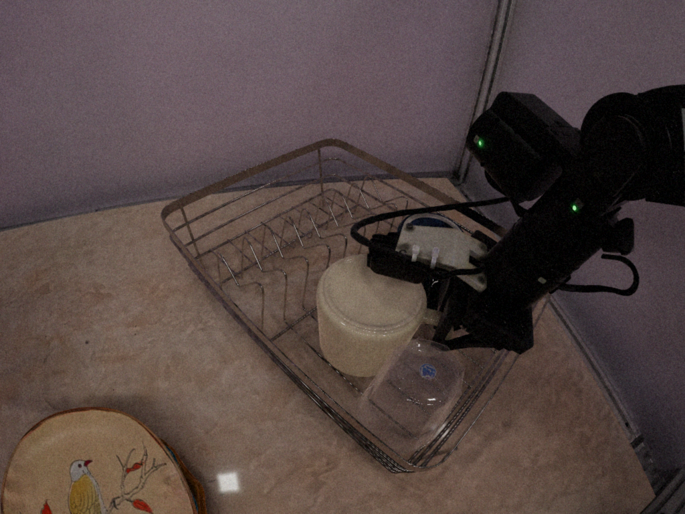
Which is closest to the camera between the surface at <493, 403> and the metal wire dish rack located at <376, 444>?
The metal wire dish rack located at <376, 444>.
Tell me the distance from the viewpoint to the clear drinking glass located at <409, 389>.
24.3 cm.
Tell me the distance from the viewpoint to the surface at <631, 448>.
30.1 cm.
